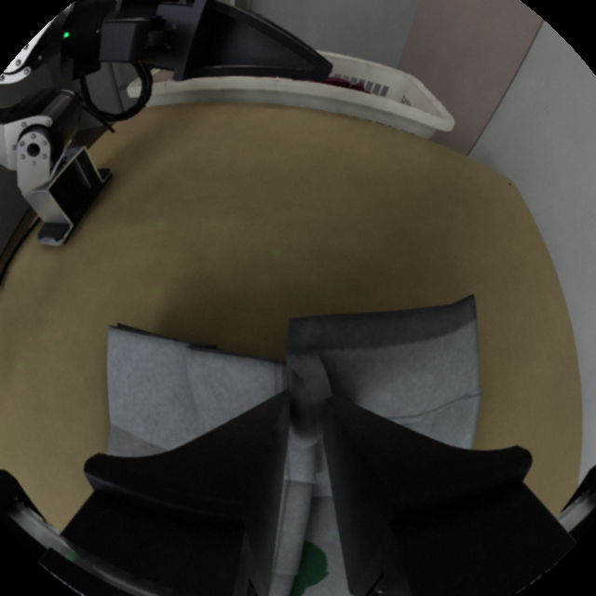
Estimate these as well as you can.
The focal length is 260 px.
Compute the depth of the surface at x=162, y=289 in camera coordinates. [cm] Leave out the unit.
17.9

what is distance of the surface at x=356, y=340 to the camera
[cm] Leave out the unit.
10.2

Is it the surface at x=376, y=250 or the surface at x=289, y=128 that's closer to the camera?
surface at x=376, y=250

The surface at x=238, y=257 — depth in cm? Leave out the unit.
19.8

How far does the surface at x=31, y=345 lie from the point of view of this shot in cm? Leave out the unit.
13.9

If I drew a straight line from the surface at x=162, y=289 to the surface at x=180, y=383, how long would it be in cm? Leave out the unit.
8.5

From this vantage point, how far off is the surface at x=180, y=383 in cm? Leave out the unit.
12.8

